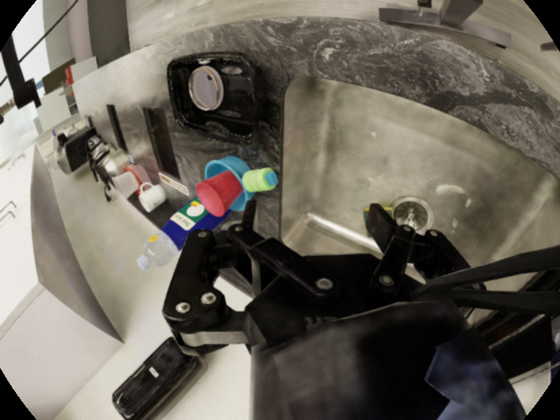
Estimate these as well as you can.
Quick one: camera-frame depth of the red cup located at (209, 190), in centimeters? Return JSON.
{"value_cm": 44.9}
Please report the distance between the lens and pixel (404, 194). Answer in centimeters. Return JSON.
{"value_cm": 42.8}
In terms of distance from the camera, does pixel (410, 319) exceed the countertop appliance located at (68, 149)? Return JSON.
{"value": false}
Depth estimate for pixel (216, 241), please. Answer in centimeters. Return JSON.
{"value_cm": 11.3}
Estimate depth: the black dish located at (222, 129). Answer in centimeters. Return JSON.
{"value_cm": 36.9}
